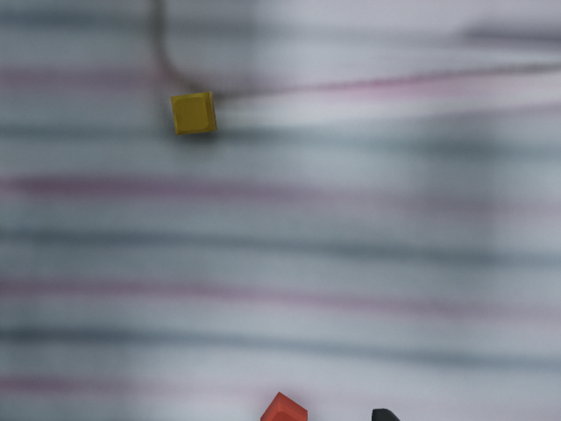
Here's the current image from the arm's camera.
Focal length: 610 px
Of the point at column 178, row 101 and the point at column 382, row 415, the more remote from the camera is the point at column 178, row 101.
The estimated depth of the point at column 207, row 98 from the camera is 15 cm.
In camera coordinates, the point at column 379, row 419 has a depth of 10 cm.
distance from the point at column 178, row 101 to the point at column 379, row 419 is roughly 9 cm
